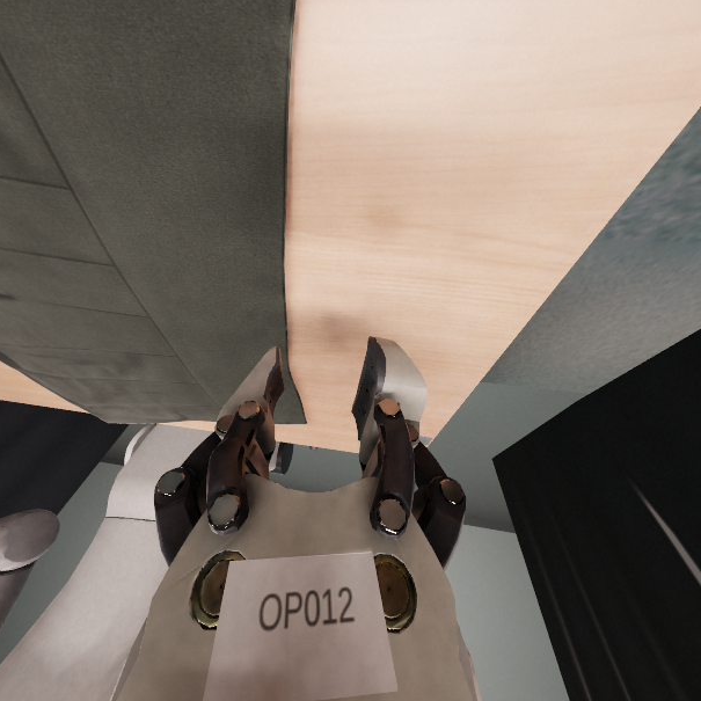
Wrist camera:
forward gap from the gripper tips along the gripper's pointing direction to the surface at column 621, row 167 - 3.2 cm
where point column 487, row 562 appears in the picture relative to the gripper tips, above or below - below
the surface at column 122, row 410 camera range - 36.6 cm
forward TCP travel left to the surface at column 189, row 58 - 5.0 cm
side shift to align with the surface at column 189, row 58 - 5.0 cm to the left
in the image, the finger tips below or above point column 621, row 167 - below
